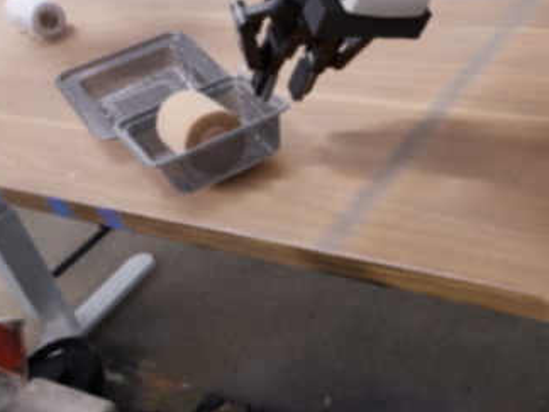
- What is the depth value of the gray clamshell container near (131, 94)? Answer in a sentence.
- The distance between the lens and the gray clamshell container near (131, 94) is 0.93 metres.
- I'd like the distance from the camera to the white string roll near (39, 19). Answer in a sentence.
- From the lens, the white string roll near (39, 19) is about 1.17 metres away.
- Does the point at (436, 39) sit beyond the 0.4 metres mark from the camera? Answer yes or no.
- Yes.
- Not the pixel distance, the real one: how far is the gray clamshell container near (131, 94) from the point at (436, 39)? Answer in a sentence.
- The distance from the gray clamshell container near (131, 94) to the point at (436, 39) is 0.34 metres.
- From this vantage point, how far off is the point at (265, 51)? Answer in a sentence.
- From the lens, the point at (265, 51) is about 0.71 metres away.
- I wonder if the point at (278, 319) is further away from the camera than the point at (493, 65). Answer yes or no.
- Yes.
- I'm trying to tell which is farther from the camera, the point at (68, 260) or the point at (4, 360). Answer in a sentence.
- Between the point at (68, 260) and the point at (4, 360), the greater distance from the camera belongs to the point at (68, 260).
